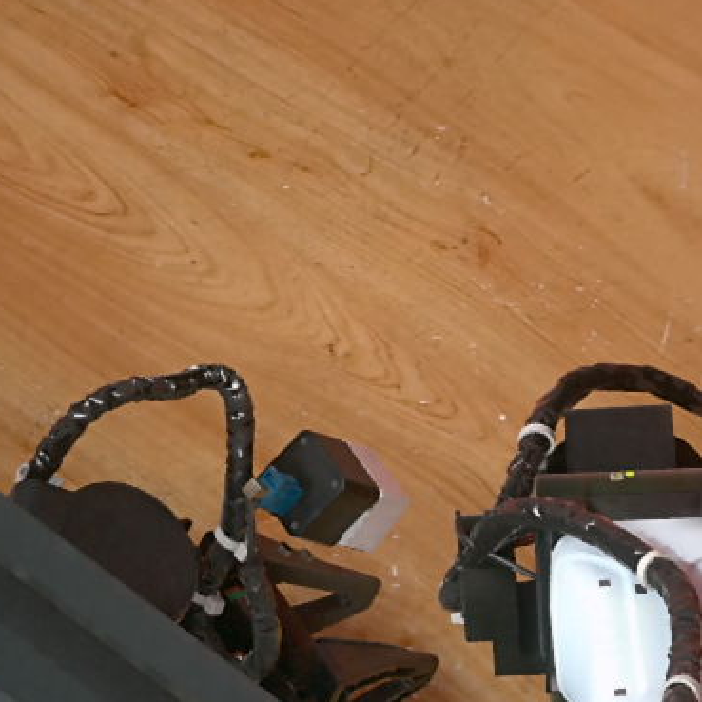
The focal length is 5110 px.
**Of the two, pixel (282, 174) and pixel (689, 489), which one is farther back?**
Pixel (282, 174)

**Tell me which of pixel (655, 562) and pixel (522, 67) sits nearer to the lens.**
Pixel (655, 562)

**depth from camera for pixel (448, 484)
In m, please. Roughly is fine.**
Roughly 2.1 metres

